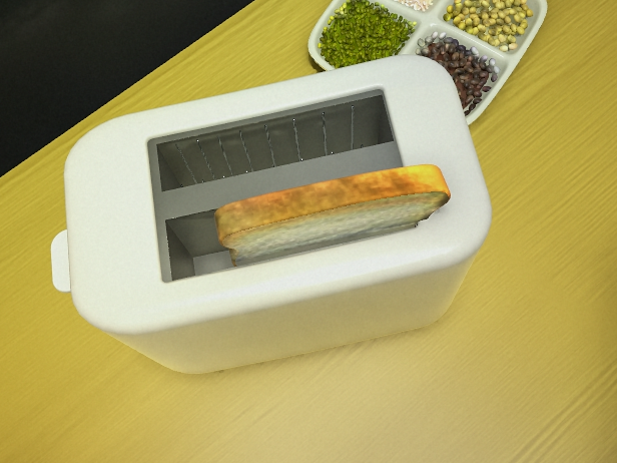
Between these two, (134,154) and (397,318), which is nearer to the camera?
(134,154)

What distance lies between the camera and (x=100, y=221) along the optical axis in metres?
0.331

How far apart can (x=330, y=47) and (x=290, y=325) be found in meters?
0.271

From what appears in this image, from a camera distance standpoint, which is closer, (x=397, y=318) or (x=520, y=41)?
(x=397, y=318)

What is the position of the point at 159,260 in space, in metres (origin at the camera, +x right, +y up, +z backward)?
(-0.077, -0.015, -0.325)

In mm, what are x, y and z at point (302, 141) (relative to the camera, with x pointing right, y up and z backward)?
(-3, 54, -380)

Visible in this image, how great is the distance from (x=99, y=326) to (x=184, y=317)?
0.044m

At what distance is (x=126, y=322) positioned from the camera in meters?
0.313

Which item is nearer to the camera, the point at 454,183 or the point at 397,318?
the point at 454,183

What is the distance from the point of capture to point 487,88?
1.684ft

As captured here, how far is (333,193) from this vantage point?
11.57 inches

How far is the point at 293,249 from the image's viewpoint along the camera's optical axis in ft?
1.064

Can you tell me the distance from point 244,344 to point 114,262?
0.336 feet

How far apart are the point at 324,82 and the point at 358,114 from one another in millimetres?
29

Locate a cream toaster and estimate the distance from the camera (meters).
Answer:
(226, 318), 0.321 meters

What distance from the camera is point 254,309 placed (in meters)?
0.317

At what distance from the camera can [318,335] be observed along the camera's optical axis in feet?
1.323

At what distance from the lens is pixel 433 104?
342 mm
